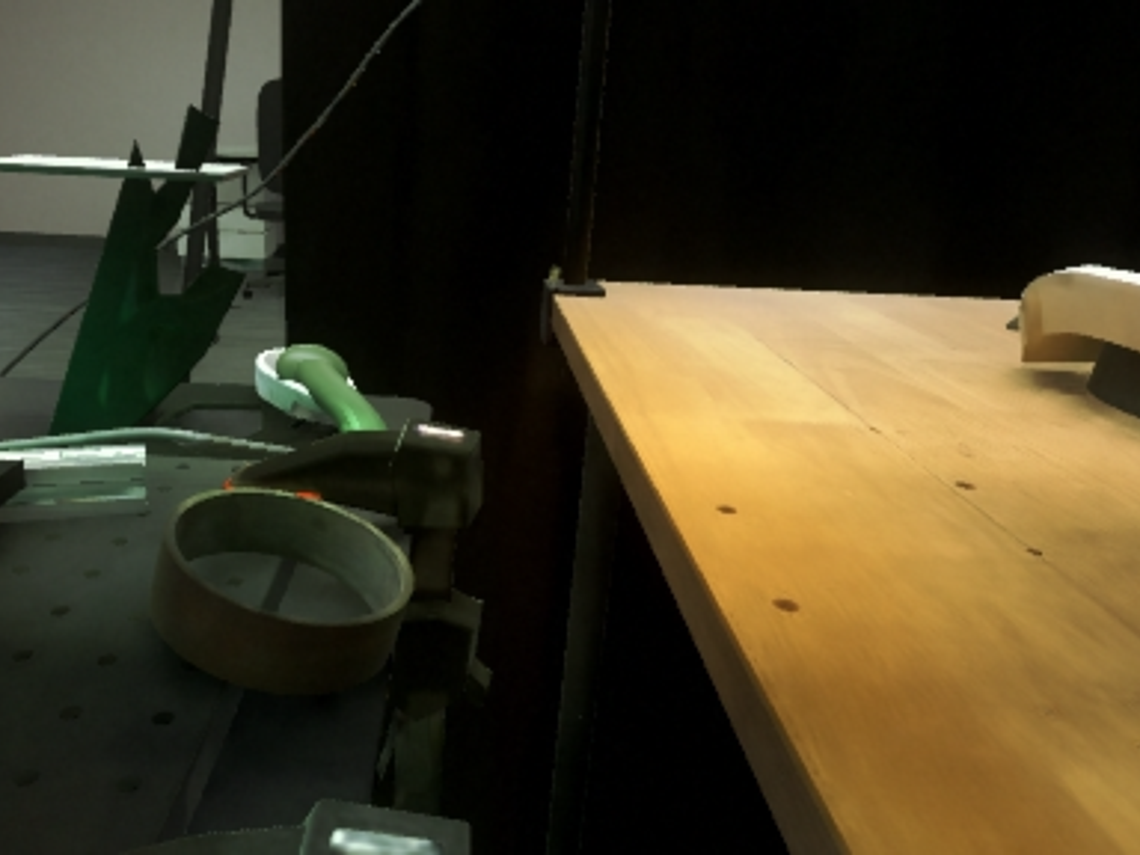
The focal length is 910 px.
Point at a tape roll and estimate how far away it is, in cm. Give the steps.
Pixel: (304, 645)
Opposite edges: (154, 561), (400, 622)
Apparent size = √((400 − 154)² + (622 − 561)²) = 253 px
Real size ≈ 7.7 cm
Depth = focal length × real size ÷ apparent size = 910 × 7.7 ÷ 253 = 27.7 cm
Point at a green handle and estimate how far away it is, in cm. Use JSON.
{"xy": [280, 375], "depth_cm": 50.3}
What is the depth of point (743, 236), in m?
0.95
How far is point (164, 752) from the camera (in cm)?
23.6
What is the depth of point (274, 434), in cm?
48.4
